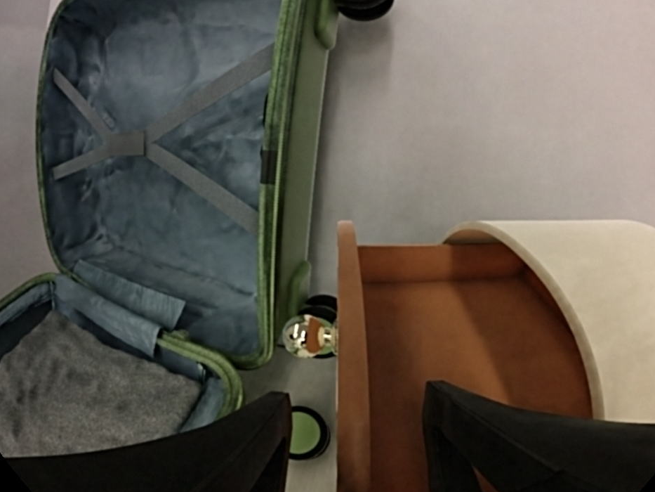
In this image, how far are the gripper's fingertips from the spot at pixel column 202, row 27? 14.3 inches.
